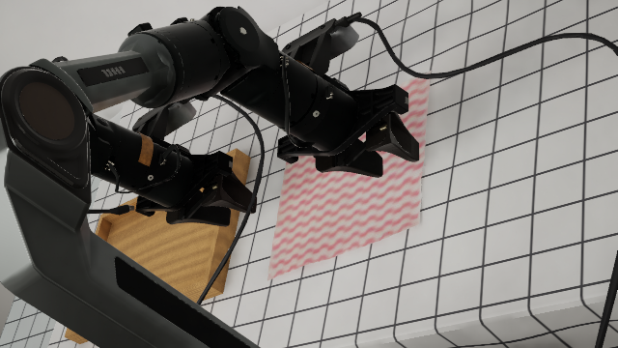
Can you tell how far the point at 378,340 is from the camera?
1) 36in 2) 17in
1

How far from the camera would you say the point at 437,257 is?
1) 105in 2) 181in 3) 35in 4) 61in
3

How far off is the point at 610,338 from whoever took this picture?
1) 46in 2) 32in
2

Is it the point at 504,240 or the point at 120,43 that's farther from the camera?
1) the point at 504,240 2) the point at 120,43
2

